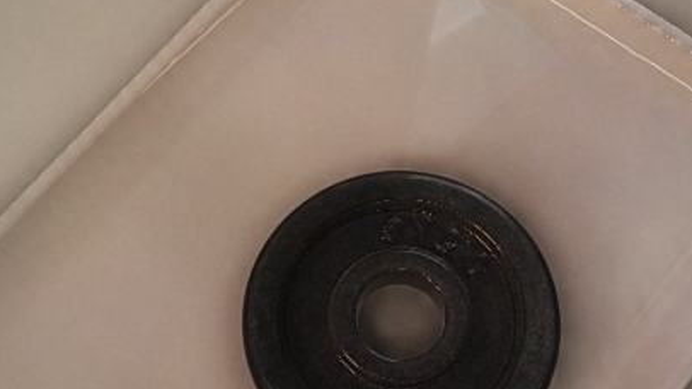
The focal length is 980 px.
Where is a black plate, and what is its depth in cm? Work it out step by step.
Position in the image: (401, 220)
Edge pixels: (242, 326), (560, 326)
Span in pixels = 560 − 242 = 318 px
Physical span ≈ 9.3 cm
Depth = focal length × physical span ÷ span in pixels = 980 × 9.3 ÷ 318 = 28.7 cm
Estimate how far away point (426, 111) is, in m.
0.32
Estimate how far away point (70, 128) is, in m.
0.33
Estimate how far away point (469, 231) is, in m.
0.30
